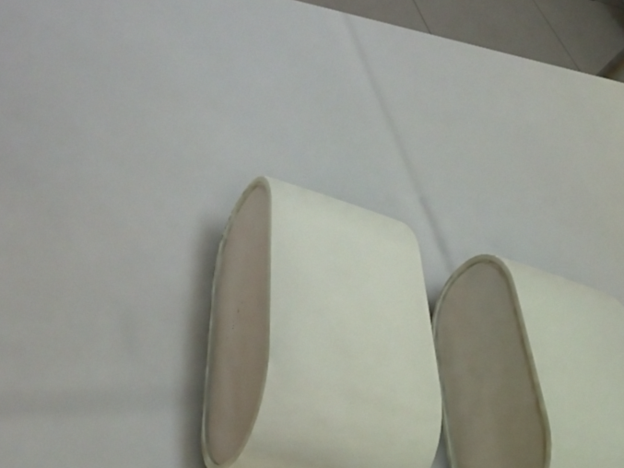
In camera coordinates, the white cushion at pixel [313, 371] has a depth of 15 cm.
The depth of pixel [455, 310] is 22 cm.
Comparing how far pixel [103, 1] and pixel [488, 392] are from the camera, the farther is pixel [103, 1].
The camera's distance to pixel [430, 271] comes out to 24 cm.
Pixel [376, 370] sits 16 cm from the camera.
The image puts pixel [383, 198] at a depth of 26 cm.
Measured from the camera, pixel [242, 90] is 25 cm away.
